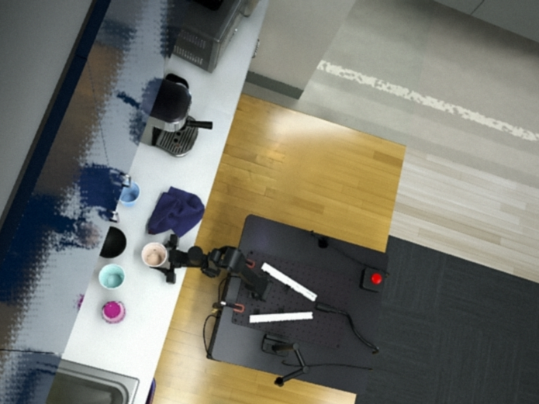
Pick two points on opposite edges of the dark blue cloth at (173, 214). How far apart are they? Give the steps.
Actual span ≈ 17.7 cm
Endpoints: (155, 207), (196, 224)
Span in pixels = √((196 - 155)² + (224 - 207)²) = 44 px
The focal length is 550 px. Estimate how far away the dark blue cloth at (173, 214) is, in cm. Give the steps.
Distance = focal length · actual span / span in pixels = 550 · 17.7 / 44 = 221.2 cm
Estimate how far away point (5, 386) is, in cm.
95.2
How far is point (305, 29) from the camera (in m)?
2.760
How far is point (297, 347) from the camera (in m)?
1.836
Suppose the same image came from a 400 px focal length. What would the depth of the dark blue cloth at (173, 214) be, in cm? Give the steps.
Distance = focal length · actual span / span in pixels = 400 · 17.7 / 44 = 160.9 cm
